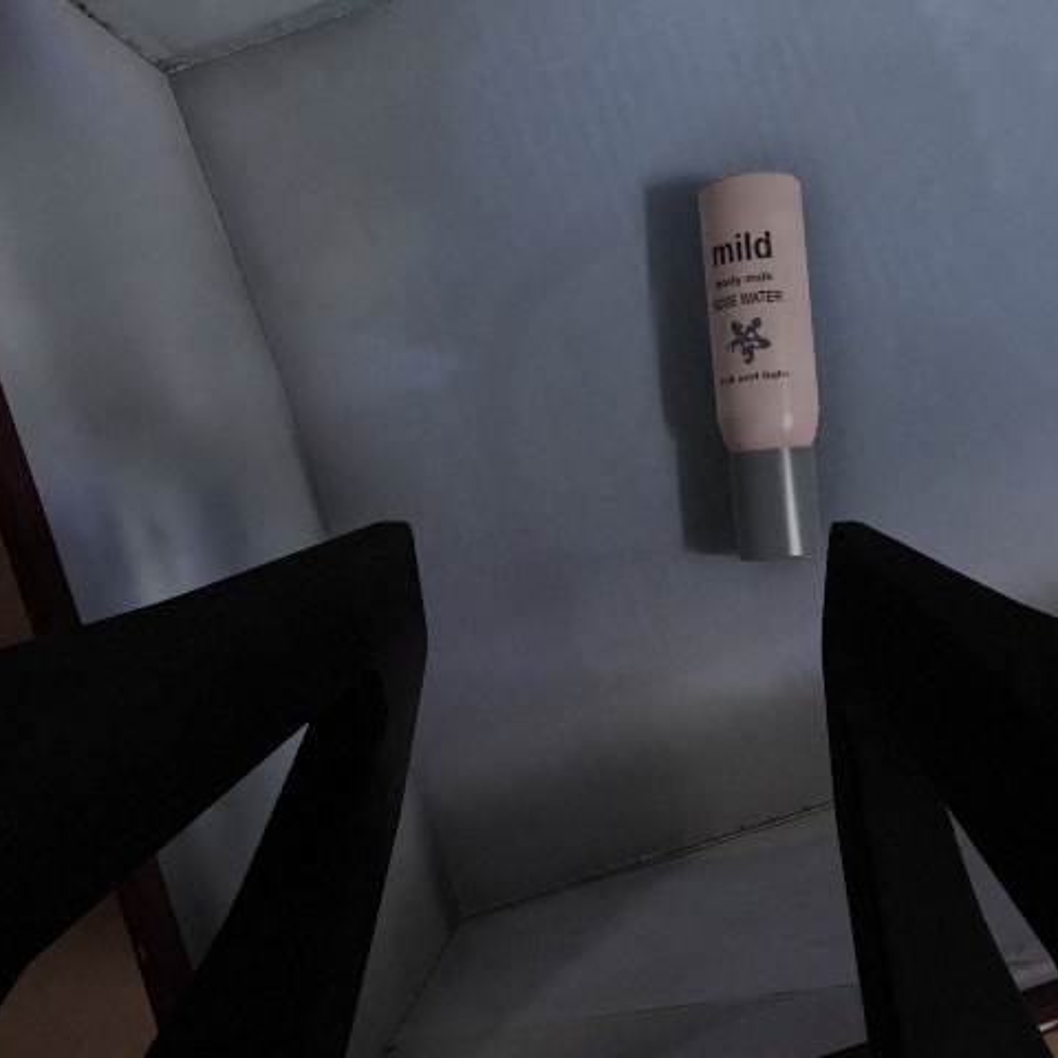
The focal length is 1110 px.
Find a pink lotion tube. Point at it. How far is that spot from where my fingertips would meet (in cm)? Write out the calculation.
Where the fingertips would meet: pixel (622, 582), depth ≈ 10.2 cm
Pink lotion tube: pixel (770, 274), depth ≈ 20.4 cm
Ahead = object depth - fingertip depth = 20.4 - 10.2 = 10.2 cm
Right of the fingertips ≈ 2.1 cm
Down from the fingertips ≈ -5.2 cm
Distance = √(ahead² + right² + down²) = √(10.2² + 2.1² + (-5.2)²) = 11.6 cm
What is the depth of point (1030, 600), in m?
0.23
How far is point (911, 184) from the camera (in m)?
0.22
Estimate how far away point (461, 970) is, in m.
0.20
